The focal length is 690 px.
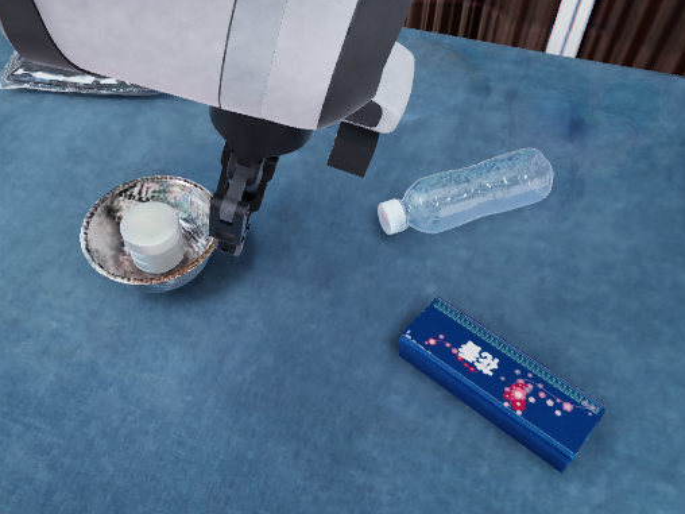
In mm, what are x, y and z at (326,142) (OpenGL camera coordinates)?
(-18, 129, -773)

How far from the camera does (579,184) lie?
2.432 ft

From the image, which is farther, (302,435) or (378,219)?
(378,219)

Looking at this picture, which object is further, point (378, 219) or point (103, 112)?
point (103, 112)

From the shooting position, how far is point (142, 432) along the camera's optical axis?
1.836 ft

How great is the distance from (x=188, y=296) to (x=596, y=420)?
368 millimetres

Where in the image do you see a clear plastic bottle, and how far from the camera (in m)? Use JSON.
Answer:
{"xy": [504, 174], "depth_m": 0.677}

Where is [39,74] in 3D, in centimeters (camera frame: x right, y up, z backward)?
(-36.1, 21.7, -80.3)

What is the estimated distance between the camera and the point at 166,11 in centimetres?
26.3

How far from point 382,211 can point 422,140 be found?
14.7 centimetres

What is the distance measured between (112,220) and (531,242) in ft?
1.364

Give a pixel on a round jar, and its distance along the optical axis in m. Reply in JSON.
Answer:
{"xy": [173, 254], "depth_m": 0.643}

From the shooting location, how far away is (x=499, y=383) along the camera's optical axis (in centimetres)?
55.2

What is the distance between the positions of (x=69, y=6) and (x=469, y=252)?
48.8 centimetres

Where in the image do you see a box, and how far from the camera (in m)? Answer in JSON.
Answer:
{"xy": [519, 391], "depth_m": 0.548}

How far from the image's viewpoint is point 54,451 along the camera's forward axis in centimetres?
54.8

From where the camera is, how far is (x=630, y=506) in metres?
0.536

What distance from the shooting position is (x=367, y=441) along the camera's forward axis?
56.1 centimetres

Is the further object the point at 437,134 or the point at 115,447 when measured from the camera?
the point at 437,134

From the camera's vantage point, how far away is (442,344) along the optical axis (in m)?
0.572
